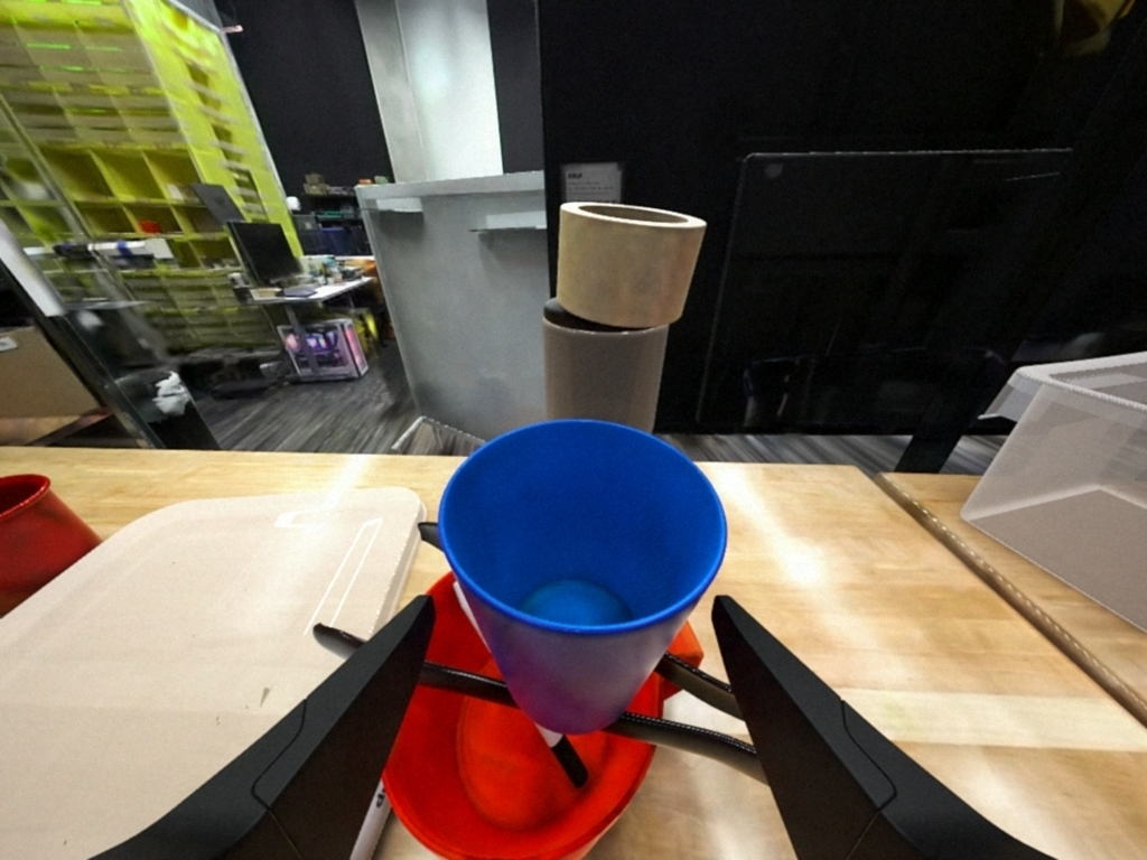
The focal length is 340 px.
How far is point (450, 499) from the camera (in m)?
0.100
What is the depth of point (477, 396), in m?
1.680
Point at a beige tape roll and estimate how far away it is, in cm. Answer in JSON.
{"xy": [653, 269], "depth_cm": 13.6}
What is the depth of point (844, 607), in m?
0.277
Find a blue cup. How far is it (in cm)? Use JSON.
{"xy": [619, 547], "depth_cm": 15.5}
